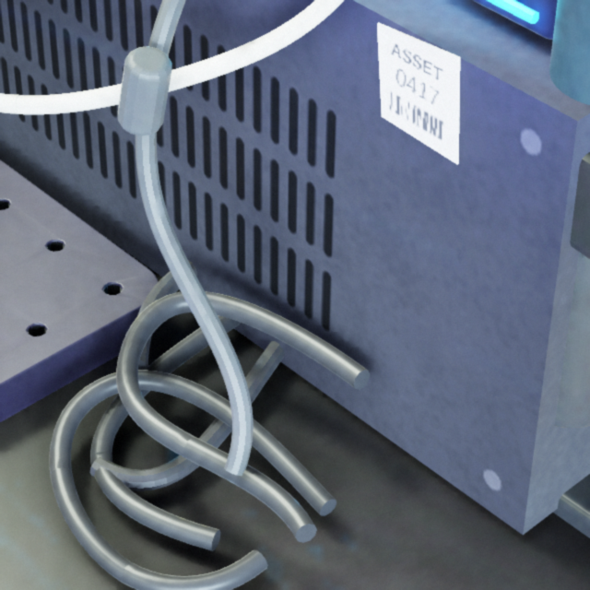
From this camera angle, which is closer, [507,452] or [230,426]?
[507,452]

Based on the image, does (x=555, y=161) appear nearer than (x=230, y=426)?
Yes

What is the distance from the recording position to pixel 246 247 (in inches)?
18.62

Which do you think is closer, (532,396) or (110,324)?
(532,396)

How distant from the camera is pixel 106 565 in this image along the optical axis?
0.425 meters

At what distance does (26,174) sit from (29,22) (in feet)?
0.190

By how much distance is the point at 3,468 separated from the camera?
45.5 cm

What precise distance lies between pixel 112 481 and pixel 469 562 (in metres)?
0.089

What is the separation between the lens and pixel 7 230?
50.9 centimetres

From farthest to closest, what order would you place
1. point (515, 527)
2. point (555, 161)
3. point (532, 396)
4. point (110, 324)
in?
1. point (110, 324)
2. point (515, 527)
3. point (532, 396)
4. point (555, 161)

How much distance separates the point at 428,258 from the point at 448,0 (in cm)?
6.0

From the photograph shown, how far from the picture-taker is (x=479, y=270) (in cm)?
40.5

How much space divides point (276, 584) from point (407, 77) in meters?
0.124

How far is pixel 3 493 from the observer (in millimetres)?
449

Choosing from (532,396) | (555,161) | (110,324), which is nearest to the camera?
(555,161)

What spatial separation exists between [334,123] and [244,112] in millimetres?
33

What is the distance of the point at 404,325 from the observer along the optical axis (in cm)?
43.6

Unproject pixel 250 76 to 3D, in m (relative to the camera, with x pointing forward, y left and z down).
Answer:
(0.438, 0.011, -0.053)

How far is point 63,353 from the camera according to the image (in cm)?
47.1

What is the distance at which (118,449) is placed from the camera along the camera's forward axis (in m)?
0.461

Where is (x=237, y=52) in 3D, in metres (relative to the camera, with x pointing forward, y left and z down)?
(0.406, 0.013, -0.054)

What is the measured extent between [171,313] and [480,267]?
9.7cm

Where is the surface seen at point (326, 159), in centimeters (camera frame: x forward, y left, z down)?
(43.0, -0.8, -3.2)
